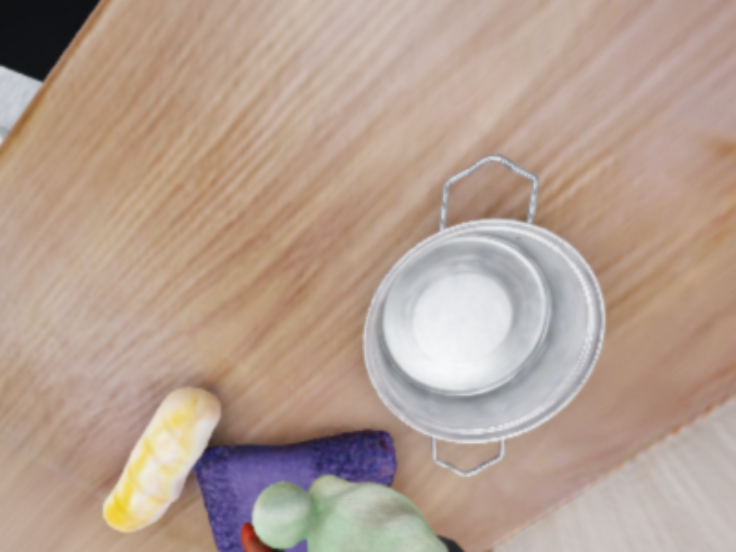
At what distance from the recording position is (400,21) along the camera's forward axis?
155mm

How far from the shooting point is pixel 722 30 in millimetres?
160

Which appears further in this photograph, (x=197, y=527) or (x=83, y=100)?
(x=197, y=527)

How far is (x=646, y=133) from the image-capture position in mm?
165

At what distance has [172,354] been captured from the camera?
0.577 ft

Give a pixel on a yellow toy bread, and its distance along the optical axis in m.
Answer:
(181,427), 0.156 m

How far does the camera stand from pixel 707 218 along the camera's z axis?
173 mm

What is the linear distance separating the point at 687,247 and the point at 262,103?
0.21 metres

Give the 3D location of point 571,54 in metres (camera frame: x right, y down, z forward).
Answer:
(0.082, -0.087, 0.159)

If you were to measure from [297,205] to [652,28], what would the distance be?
0.16 metres

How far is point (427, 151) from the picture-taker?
16.4 centimetres

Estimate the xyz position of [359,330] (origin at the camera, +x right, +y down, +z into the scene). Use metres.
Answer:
(-0.005, 0.031, 0.177)

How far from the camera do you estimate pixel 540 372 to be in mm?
171

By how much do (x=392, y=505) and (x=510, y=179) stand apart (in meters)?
0.14

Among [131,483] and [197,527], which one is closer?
[131,483]

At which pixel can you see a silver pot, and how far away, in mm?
[453, 354], 178 mm

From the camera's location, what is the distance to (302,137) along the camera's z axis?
161 mm

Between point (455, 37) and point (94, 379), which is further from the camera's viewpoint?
point (94, 379)

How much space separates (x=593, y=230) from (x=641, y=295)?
1.68 inches
